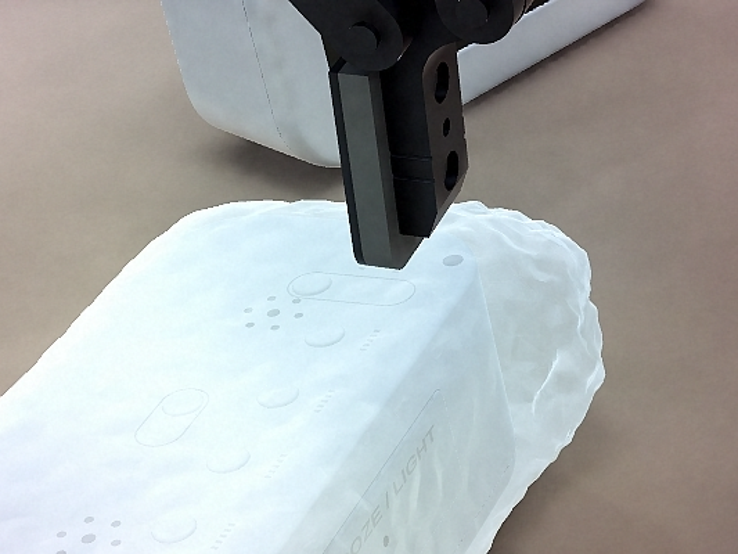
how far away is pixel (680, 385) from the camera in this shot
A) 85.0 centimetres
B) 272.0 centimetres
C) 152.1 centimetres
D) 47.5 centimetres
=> D
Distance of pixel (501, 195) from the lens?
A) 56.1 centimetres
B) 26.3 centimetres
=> A
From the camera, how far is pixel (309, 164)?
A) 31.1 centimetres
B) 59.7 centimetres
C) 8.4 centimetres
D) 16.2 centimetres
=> B
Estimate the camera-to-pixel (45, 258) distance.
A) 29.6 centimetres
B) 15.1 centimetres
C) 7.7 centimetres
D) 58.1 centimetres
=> D
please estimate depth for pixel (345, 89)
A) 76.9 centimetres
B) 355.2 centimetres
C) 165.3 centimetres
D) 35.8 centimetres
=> D
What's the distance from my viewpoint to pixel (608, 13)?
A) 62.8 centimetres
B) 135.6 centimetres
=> A
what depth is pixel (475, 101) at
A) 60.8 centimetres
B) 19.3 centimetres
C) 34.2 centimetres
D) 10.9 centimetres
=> A
